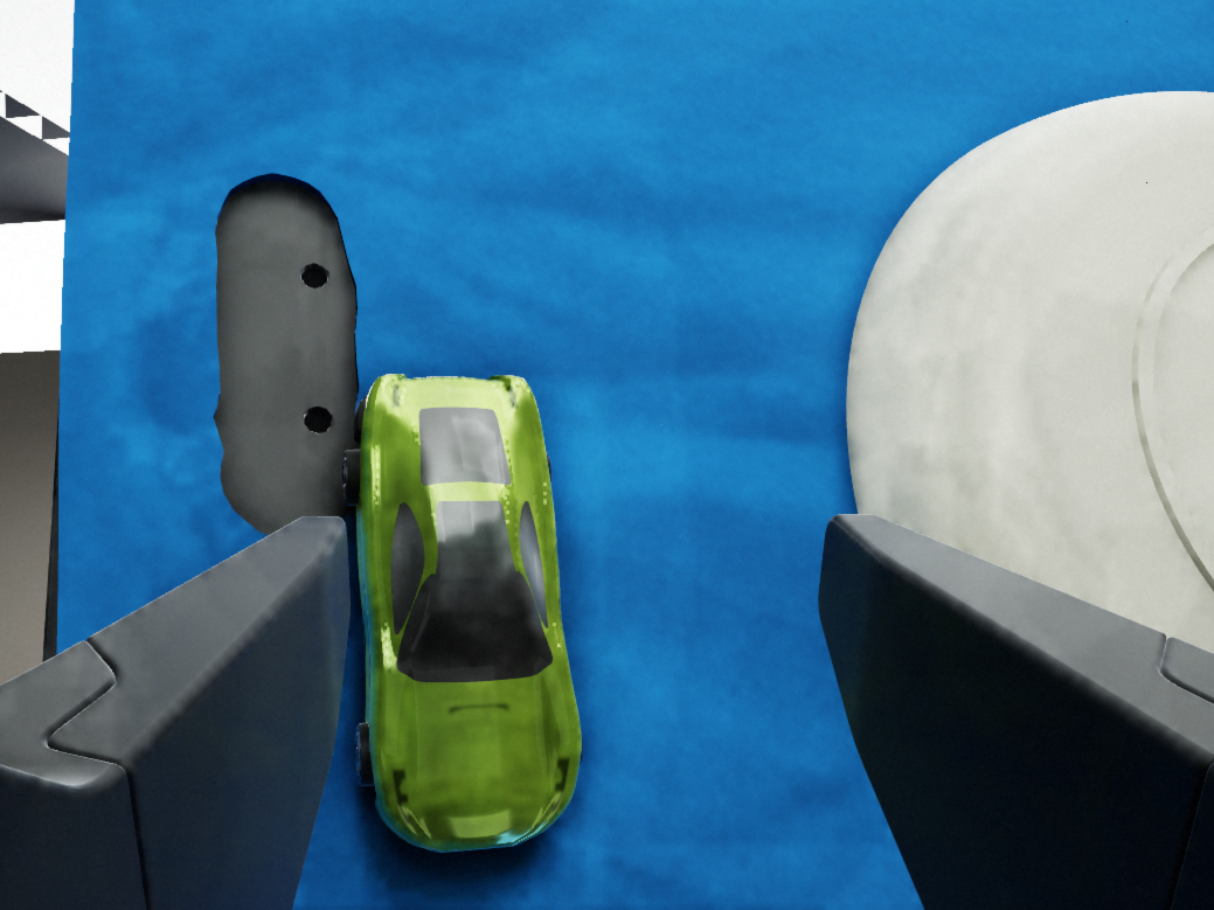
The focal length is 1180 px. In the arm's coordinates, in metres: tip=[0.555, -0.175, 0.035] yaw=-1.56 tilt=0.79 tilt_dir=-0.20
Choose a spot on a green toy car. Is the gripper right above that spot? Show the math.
Green toy car: pixel (500, 683)
Going straight down, the gripper lands at: (448, 703)
Gap right in the image ≈ 0.008 m
Gap up in the image ≈ 0.003 m
Image right, in the arm's axes = (cos(yaw), sin(yaw)) = (cos(-1.56), sin(-1.56)) = (0.011, -1.000)
Image up, in the arm's axes = (-sin(yaw), cos(yaw)) = (1.000, 0.011)
Move = gap right × image right + gap up × image up = 0.008 × (0.011, -1.000) + 0.003 × (1.000, 0.011) = (0.003, -0.008) m
Target = tip + move = (0.555, -0.175) + (0.003, -0.008) = (0.558, -0.183) m
Length of the move = √(0.003² + (-0.008)²) = 0.009 m
Lined up (within 0.02 m)? 0.009 < 0.02, so yes
